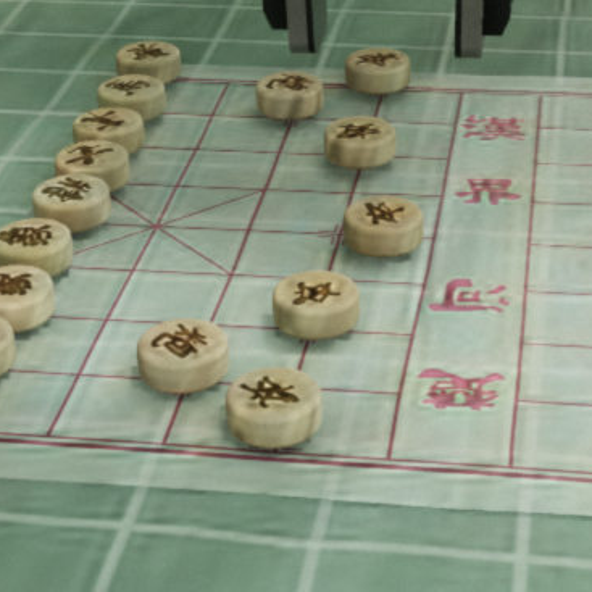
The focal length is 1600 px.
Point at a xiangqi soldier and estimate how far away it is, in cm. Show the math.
Position in the image: (326, 308)
Edges: (272, 305), (359, 305)
Span in the image = 359 − 272 = 87 px
Physical span ≈ 2.5 cm
Depth = focal length × physical span ÷ span in the image = 1600 × 2.5 ÷ 87 = 46.0 cm
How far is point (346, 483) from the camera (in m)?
0.400
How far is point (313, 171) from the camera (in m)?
0.556
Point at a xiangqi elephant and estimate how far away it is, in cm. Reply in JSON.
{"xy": [2, 289], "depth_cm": 46.6}
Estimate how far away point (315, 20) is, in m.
0.412
